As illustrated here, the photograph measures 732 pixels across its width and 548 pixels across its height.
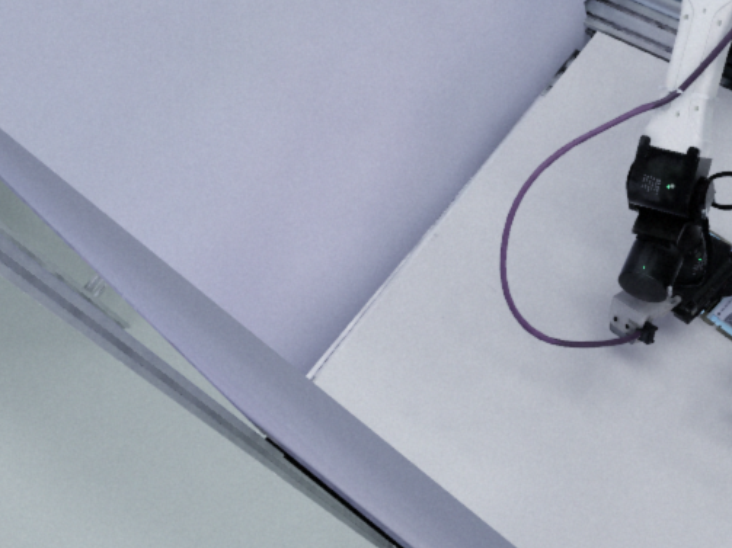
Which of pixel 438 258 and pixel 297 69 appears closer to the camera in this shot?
pixel 297 69

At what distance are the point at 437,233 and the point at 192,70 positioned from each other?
0.53 m

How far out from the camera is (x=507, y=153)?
1.58 meters

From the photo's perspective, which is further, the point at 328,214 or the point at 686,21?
the point at 328,214

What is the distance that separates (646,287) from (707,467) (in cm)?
26.2

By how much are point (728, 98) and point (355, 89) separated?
535 millimetres

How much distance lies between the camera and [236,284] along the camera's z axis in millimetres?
1353

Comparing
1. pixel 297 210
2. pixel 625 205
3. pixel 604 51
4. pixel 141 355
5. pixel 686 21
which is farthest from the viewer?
pixel 604 51

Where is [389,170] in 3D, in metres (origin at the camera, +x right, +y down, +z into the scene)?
(0.031, -0.136, 1.470)

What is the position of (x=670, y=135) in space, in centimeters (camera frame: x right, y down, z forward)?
(31.1, -14.1, 112.8)

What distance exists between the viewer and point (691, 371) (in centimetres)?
135.0

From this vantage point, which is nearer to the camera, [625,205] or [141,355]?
[141,355]

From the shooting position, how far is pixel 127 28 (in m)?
1.04

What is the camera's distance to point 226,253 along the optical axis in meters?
1.31

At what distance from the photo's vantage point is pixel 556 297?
145.3 centimetres

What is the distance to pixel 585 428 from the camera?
1.36 metres

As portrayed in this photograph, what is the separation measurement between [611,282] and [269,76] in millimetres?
531

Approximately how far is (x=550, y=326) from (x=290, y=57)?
494mm

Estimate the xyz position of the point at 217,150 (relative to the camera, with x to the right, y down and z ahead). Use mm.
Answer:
(-160, -134, 1210)

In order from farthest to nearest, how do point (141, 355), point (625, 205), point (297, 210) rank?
point (625, 205) > point (297, 210) > point (141, 355)

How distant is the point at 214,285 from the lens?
4.341 ft

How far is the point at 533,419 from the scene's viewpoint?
1.39m

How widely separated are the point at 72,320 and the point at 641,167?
60.4cm
